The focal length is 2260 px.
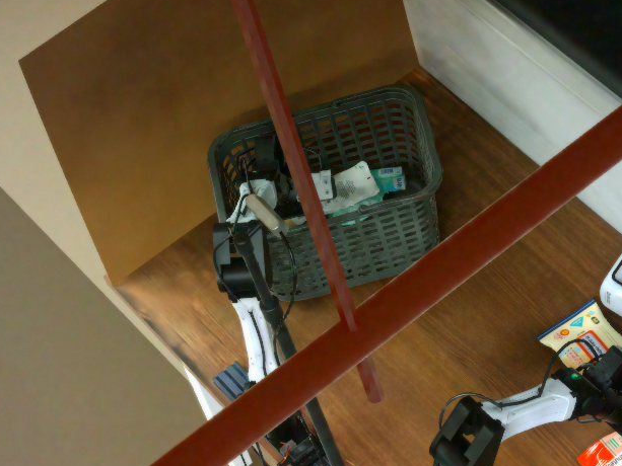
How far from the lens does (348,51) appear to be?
4.637 m

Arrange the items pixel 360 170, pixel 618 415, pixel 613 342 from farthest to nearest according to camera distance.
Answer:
pixel 360 170 → pixel 613 342 → pixel 618 415

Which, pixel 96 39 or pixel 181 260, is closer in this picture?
pixel 96 39

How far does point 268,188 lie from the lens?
417.5 centimetres

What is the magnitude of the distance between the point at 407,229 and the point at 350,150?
0.278 metres

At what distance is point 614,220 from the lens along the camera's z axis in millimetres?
4408

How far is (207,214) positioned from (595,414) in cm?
112.8

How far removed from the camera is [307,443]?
4219 millimetres

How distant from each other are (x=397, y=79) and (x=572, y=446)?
1.004 meters

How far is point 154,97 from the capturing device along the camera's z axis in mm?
4357

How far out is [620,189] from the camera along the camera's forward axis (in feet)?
14.064

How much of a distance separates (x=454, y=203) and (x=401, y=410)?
500mm

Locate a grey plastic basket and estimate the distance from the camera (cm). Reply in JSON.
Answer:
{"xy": [379, 244], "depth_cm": 449.3}

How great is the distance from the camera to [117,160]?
14.433ft

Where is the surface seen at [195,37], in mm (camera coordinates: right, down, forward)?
(-221, -374, 4325)

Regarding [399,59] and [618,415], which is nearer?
[618,415]

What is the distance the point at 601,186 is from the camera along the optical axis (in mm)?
4360

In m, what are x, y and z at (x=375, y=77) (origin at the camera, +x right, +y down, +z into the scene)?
(0.136, -0.326, 4.739)
